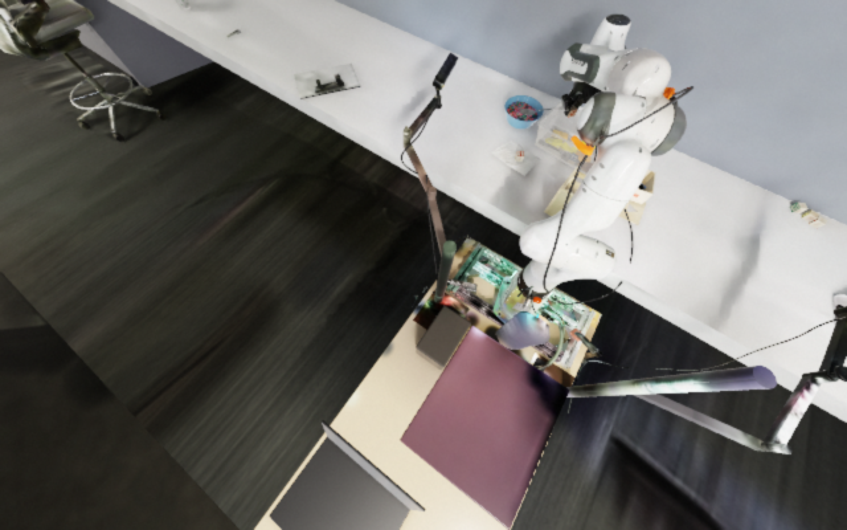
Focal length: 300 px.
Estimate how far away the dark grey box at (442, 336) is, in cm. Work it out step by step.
Real size ≈ 18.4 cm
Endpoints: (427, 360), (458, 314)
Size in the image = √((458 - 427)² + (360 - 314)²) = 55 px
Distance = focal length × real size / size in the image = 300 × 18.4 / 55 = 100.4 cm
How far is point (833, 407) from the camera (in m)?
0.95
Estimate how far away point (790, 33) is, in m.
0.92
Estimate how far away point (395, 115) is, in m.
1.40
